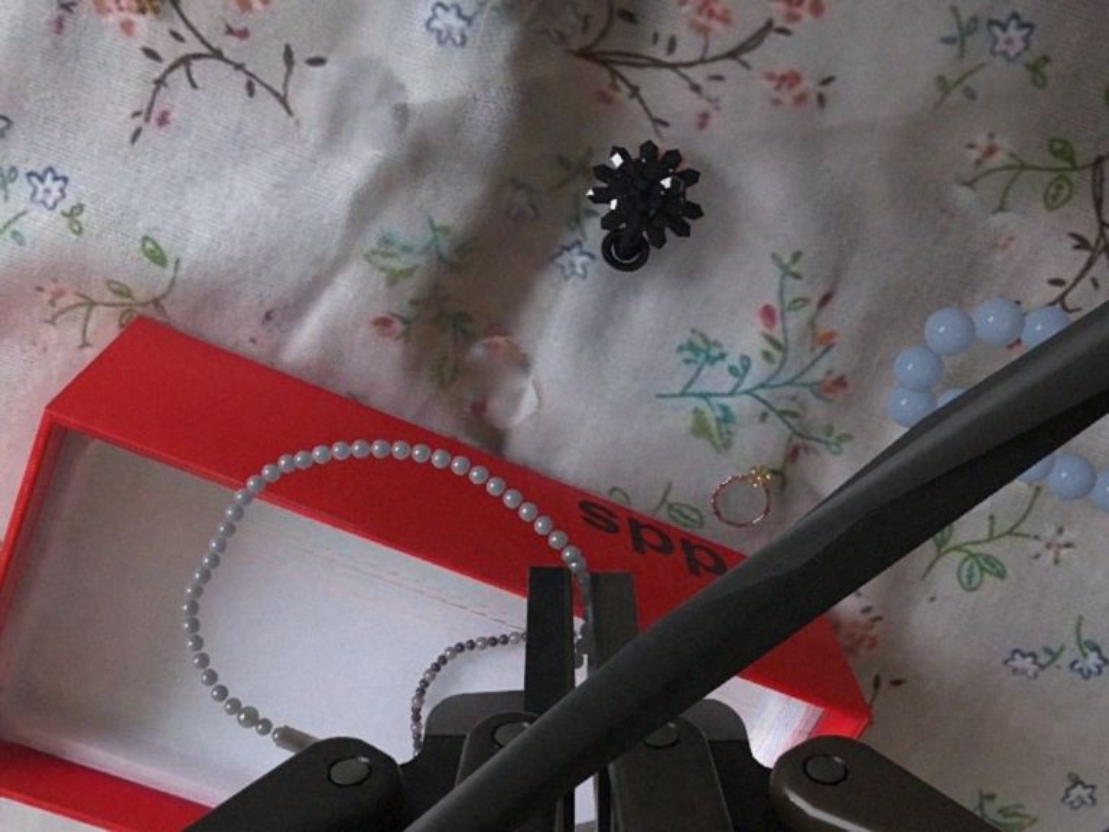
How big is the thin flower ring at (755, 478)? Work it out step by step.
Physical size ≈ 1.4 cm
Edge pixels: (716, 514), (768, 488)
Size in the image = √((768 - 716)² + (514 - 488)²) = 58 px
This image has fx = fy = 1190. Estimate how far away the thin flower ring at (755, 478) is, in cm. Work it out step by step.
Distance from the camera = focal length × physical size / size in the image = 1190 × 1.4 / 58 = 28.7 cm
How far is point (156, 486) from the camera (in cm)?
25.5
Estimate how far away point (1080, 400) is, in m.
0.064
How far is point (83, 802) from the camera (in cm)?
26.3
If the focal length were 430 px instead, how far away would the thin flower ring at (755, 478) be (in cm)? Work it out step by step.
Distance from the camera = focal length × physical size / size in the image = 430 × 1.4 / 58 = 10.4 cm
